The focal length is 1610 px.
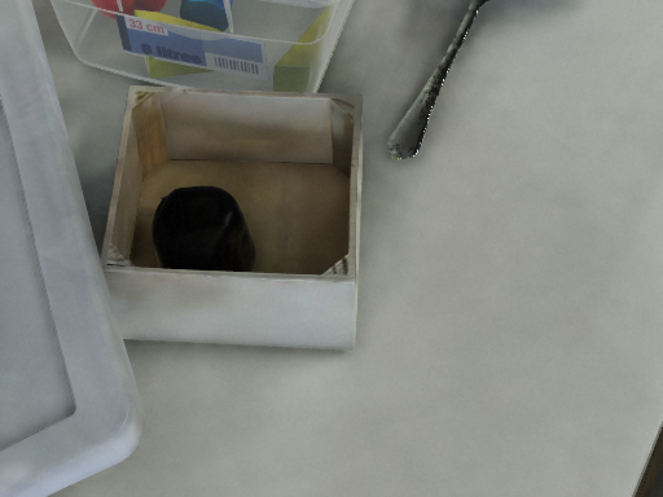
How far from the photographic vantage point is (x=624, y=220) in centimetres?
92.5

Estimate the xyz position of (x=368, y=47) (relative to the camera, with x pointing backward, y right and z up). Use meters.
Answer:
(-1.008, 0.023, 0.126)

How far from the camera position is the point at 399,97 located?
0.982 m

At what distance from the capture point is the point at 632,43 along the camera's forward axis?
1.013 m

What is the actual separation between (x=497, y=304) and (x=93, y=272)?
8.95 inches

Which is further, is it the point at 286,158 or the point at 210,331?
the point at 286,158

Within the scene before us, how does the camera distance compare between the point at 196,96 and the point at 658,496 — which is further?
the point at 658,496

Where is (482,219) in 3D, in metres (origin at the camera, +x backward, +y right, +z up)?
(-0.924, 0.087, 0.017)

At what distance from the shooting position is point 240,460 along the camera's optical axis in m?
0.824

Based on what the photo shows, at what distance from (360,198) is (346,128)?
43 mm

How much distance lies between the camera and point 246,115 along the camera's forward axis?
910mm

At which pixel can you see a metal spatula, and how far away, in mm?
(412, 135), 953 mm

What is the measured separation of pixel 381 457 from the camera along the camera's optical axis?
2.710 ft

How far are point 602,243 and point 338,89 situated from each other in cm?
19.1

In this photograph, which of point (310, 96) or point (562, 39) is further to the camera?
point (562, 39)

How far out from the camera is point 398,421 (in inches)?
33.05

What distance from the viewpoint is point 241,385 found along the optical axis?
2.796 feet

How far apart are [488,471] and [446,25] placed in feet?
1.066
